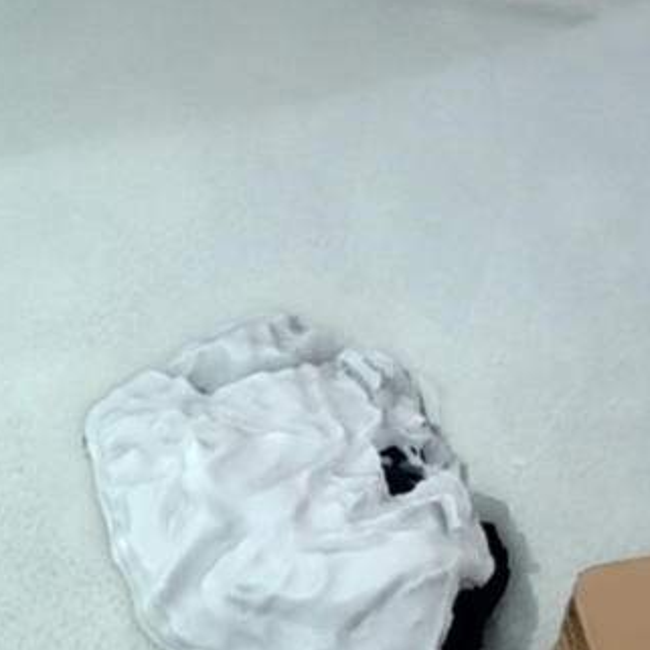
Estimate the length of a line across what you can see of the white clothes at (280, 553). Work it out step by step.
Physical size ≈ 28.9 cm
Edges: (135, 612), (461, 482)
Apparent size = sqrt((461 - 135)^2 + (612 - 482)^2) = 351 px
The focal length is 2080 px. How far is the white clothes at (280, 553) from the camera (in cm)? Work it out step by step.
Depth = focal length * physical size / apparent size = 2080 * 28.9 / 351 = 171.3 cm
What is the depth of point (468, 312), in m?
1.935
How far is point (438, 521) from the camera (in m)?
1.729
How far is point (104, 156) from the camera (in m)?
1.990
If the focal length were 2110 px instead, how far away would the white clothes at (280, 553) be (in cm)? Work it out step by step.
Depth = focal length * physical size / apparent size = 2110 * 28.9 / 351 = 173.7 cm
